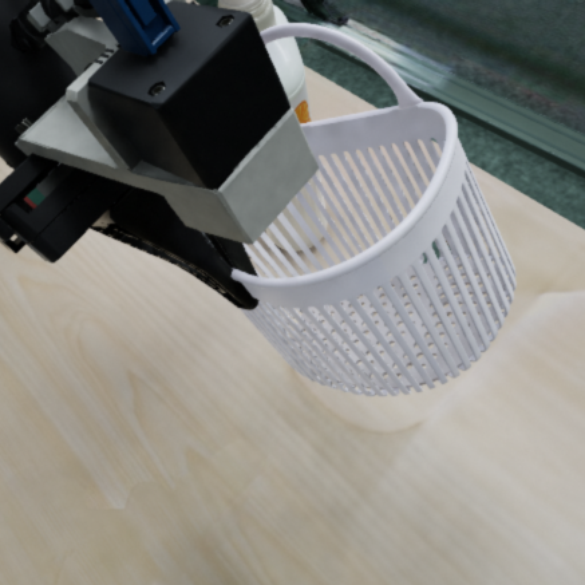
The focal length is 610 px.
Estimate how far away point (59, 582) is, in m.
0.42
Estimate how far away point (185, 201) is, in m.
0.15
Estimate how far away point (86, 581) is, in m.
0.42
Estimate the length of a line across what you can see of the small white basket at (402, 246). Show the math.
Real size ≈ 13.5 cm
Edge pixels: (360, 394), (398, 75)
Size in the image = √((398 - 360)² + (394 - 75)²) = 321 px
